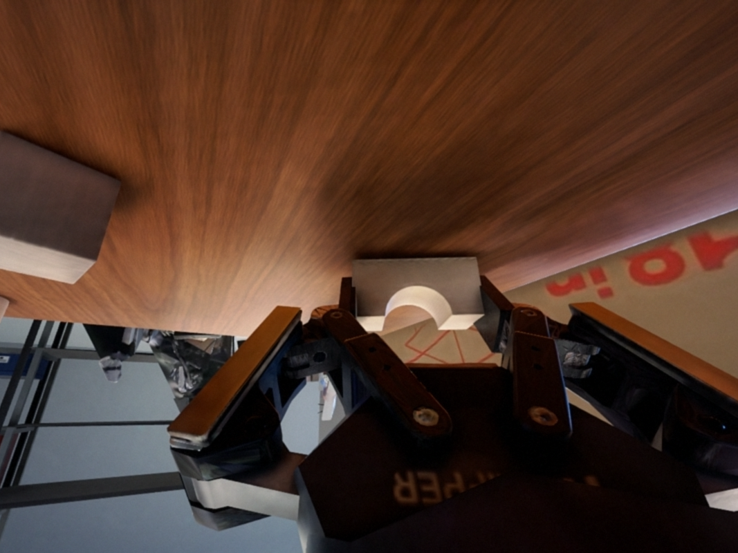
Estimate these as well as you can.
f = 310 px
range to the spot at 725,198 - 12.4 centimeters
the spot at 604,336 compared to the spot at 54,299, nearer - The spot at 604,336
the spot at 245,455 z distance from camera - 6.8 centimeters
